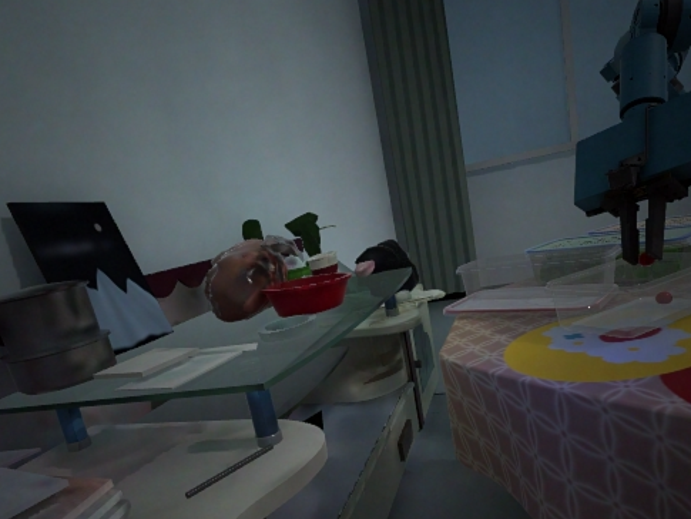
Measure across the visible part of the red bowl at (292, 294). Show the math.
Physical size: about 14.5 cm
Opposite edges: (270, 303), (346, 288)
Size in the image = sqrt((346 - 270)^2 + (303 - 288)^2) = 77 px
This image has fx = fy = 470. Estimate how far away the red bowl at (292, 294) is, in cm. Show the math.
Distance from the camera = focal length * physical size / size in the image = 470 * 14.5 / 77 = 88.5 cm
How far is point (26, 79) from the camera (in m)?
0.87
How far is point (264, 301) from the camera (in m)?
0.92
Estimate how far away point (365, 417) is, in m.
1.17
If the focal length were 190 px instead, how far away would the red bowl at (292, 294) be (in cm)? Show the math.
Distance from the camera = focal length * physical size / size in the image = 190 * 14.5 / 77 = 35.8 cm
